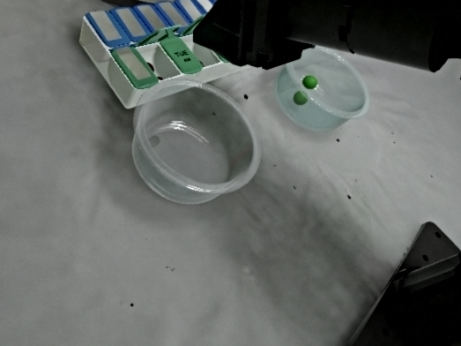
> I need the width of the translucent bowl near (x=170, y=146). Report lengths in mm. Just the number.
101
> If I'm looking through this camera, how far away is the translucent bowl near (x=170, y=146) in mm? Just the number.
341
